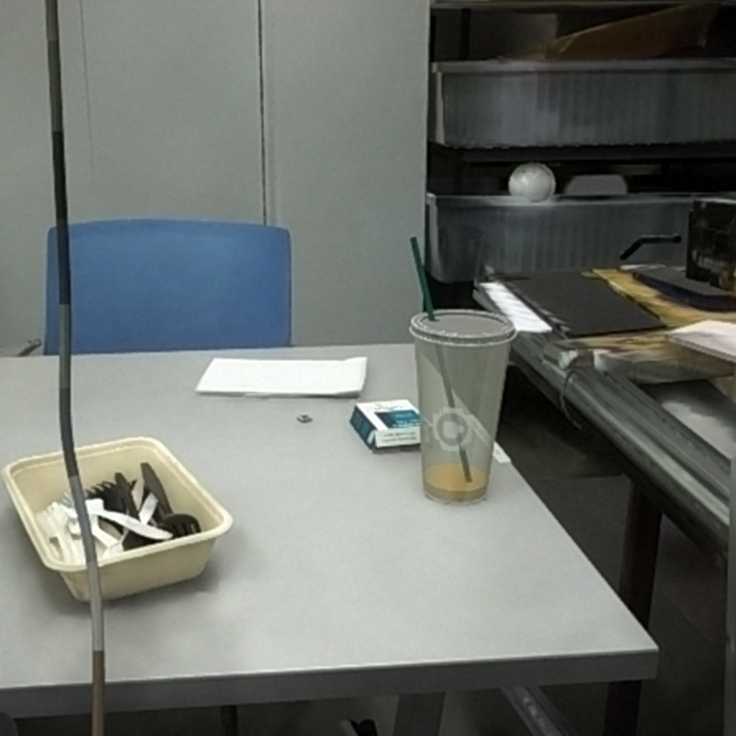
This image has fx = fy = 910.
| shallower of the plastic cup at 461,463 and the white paper napkin at 344,372 | plastic cup |
| d(the plastic cup at 461,463, point 81,323) (centimetres) | 94.3 |
| the small box at 404,425 camera distance (centimetres) | 101.1 |
